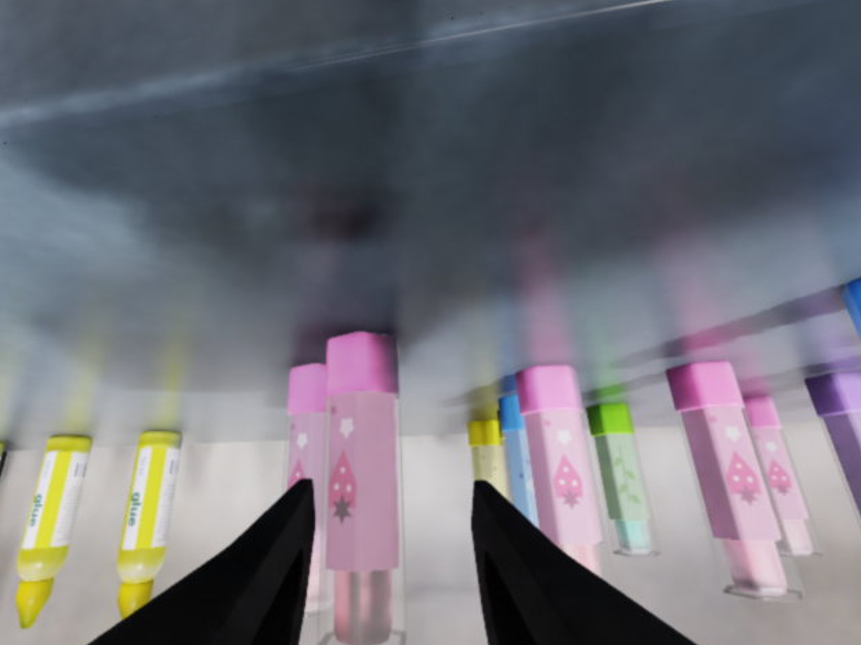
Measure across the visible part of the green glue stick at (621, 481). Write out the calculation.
True span ≈ 2.3 cm
Edge pixels: (600, 486), (643, 476)
Span in pixels = √((643 − 600)² + (486 − 476)²) = 44 px
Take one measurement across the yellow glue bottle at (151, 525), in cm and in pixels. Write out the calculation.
True span ≈ 2.9 cm
Edge pixels: (124, 520), (168, 528)
Span in pixels = √((168 − 124)² + (528 − 520)²) = 45 px
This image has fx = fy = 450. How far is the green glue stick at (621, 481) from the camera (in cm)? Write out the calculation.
Distance = focal length × true span ÷ span in pixels = 450 × 2.3 ÷ 44 = 23.5 cm
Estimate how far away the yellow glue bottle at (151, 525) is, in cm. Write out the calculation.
Distance = focal length × true span ÷ span in pixels = 450 × 2.9 ÷ 45 = 29.0 cm
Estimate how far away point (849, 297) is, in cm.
10.3
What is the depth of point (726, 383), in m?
0.163
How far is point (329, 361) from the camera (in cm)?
13.0
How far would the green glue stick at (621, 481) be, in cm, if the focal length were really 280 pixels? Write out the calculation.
Distance = focal length × true span ÷ span in pixels = 280 × 2.3 ÷ 44 = 14.6 cm
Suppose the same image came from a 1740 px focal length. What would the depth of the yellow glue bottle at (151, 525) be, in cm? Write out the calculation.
Distance = focal length × true span ÷ span in pixels = 1740 × 2.9 ÷ 45 = 112.1 cm
